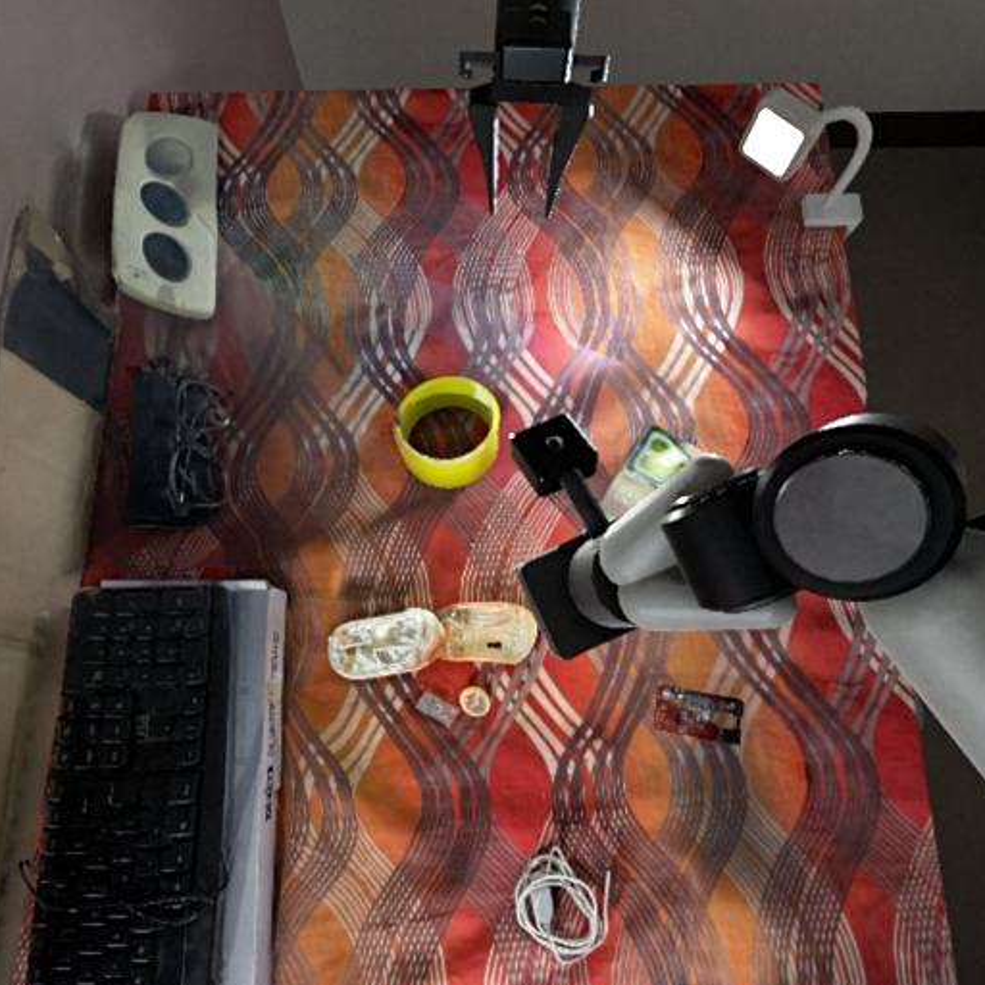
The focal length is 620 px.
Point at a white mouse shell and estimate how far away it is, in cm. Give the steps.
Pixel: (414, 628)
Edges: (329, 658), (446, 632)
Apparent size = sqrt((446 - 329)**2 + (658 - 632)**2) = 120 px
Physical size ~ 10.4 cm
Depth = focal length * physical size / apparent size = 620 * 10.4 / 120 = 53.7 cm
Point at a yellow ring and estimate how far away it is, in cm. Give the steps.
Pixel: (433, 395)
Edges: (446, 377), (446, 486)
Apparent size = 486 - 377 = 109 px
Physical size ~ 9.9 cm
Depth = focal length * physical size / apparent size = 620 * 9.9 / 109 = 56.3 cm
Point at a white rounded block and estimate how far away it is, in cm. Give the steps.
Pixel: (149, 222)
Edges: (113, 215), (215, 215)
Apparent size = 215 - 113 = 102 px
Physical size ~ 9.9 cm
Depth = focal length * physical size / apparent size = 620 * 9.9 / 102 = 60.2 cm
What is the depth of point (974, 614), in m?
0.202
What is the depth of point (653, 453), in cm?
57.7
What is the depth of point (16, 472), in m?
0.524
